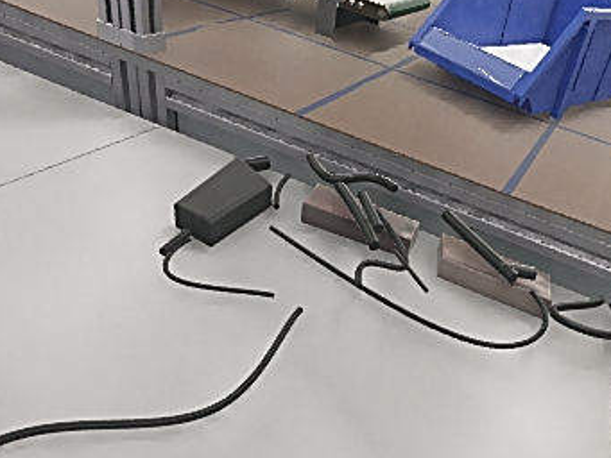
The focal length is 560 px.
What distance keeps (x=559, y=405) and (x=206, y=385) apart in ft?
0.863

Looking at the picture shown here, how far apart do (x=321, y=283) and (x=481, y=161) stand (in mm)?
221

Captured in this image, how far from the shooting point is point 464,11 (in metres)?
0.784

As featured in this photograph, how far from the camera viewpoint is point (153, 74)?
2.459ft

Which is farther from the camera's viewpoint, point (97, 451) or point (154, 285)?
point (154, 285)

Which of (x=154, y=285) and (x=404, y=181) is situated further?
(x=404, y=181)

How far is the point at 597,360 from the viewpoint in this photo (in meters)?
0.441

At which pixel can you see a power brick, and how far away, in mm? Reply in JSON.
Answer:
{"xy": [205, 212], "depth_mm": 533}

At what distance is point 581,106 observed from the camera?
2.554 feet

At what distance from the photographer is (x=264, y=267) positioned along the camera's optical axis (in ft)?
1.709

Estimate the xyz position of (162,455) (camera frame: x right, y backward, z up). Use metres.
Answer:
(-0.082, -0.361, -0.138)

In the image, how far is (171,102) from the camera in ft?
2.429

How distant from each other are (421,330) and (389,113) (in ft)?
0.970

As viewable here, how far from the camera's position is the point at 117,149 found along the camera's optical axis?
0.677m

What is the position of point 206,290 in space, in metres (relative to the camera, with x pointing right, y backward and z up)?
(-0.075, -0.490, -0.052)

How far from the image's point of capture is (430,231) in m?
0.633

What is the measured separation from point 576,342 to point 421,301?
0.145 m

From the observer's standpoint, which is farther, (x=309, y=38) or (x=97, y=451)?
(x=309, y=38)

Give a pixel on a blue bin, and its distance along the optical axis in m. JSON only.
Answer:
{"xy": [604, 67], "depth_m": 0.747}
